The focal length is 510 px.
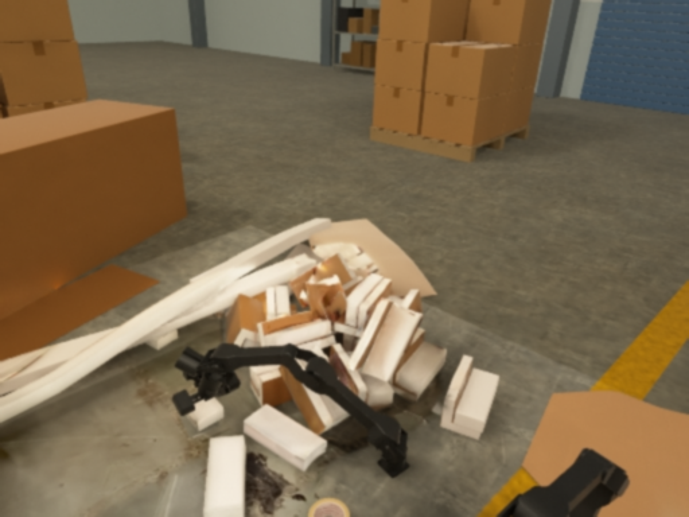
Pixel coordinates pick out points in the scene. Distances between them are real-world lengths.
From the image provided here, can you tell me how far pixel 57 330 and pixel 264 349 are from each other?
41.03 inches

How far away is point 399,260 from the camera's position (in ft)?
7.141

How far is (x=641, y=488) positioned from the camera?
134.7 centimetres

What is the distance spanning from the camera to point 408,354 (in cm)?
169.3

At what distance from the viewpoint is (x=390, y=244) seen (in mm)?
2353

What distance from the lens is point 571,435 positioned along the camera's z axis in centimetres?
150.8

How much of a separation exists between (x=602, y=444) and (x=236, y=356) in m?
1.076

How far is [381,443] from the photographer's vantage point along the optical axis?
1313 mm

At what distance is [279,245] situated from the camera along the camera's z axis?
231.1 centimetres

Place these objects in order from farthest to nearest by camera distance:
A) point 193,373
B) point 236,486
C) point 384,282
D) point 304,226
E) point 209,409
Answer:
point 304,226, point 384,282, point 209,409, point 193,373, point 236,486

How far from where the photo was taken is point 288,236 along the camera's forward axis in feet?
7.857

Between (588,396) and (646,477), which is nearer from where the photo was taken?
(646,477)

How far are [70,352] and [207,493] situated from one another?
73.7cm

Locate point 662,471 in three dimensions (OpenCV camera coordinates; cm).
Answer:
(86.9, 58.2, 139.5)

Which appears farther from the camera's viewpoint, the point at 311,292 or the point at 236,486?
the point at 311,292

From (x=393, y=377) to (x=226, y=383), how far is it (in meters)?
0.552

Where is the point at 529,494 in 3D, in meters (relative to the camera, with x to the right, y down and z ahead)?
(0.286, 0.365, 0.791)
